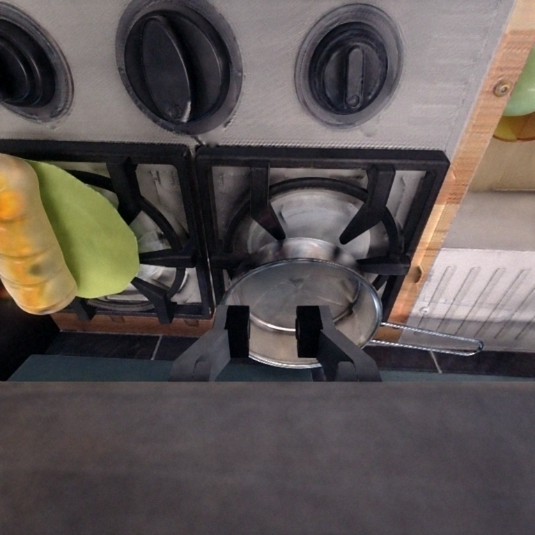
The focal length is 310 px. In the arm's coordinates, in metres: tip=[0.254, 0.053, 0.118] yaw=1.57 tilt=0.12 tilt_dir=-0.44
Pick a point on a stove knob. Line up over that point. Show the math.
Stove knob: pixel (188, 74)
Going straight down, the gripper lands at: (276, 246)
Gap right in the image ~ -0.038 m
Gap up in the image ~ 0.089 m
Image right, in the arm's axes = (cos(yaw), sin(yaw)) = (cos(1.57), sin(1.57)) = (0.001, 1.000)
Image up, in the arm's axes = (-sin(yaw), cos(yaw)) = (-1.000, 0.001)
Move = gap right * image right + gap up * image up = -0.038 * (0.001, 1.000) + 0.089 * (-1.000, 0.001) = (-0.089, -0.038) m
New position = tip + move = (0.254, 0.053) + (-0.089, -0.038) = (0.165, 0.015) m
Distance to move = sqrt((-0.089)**2 + (-0.038)**2) = 0.097 m
Lined up to begin with (within 0.02 m)? 0.097 >= 0.02, so no
